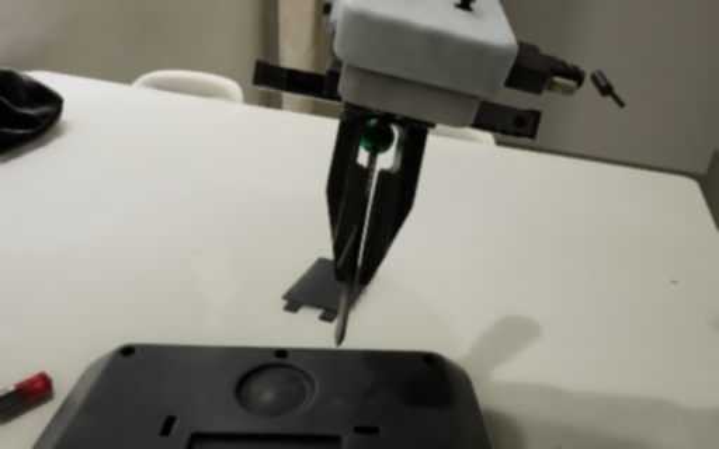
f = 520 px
The segment joining the chair at (x=191, y=87) and the battery at (x=18, y=397) has a length of 769 mm.
The distance from the camera to the chair at (x=191, y=87) is 921 mm.
The z-distance from the camera to the battery at (x=18, y=397) is 238 mm.
